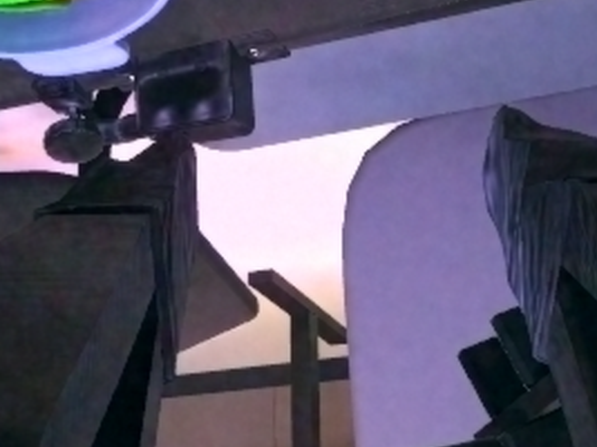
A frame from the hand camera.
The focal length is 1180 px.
Question: Could you tell me how far apart point (12, 314) and point (155, 262) really are, in millimeters?
Answer: approximately 30 millimeters

Question: Determine whether point (155, 262) or point (27, 436) is closer to the camera.
Answer: point (27, 436)

Question: Which of these is closer to the viewer: point (1, 106) or point (12, 314)?
Answer: point (12, 314)

Question: Can you tell if point (81, 338) is closer to the camera than point (162, 233)?
Answer: yes

Question: What distance is point (193, 110) from the camera at, in millimeters?
Answer: approximately 507 millimeters

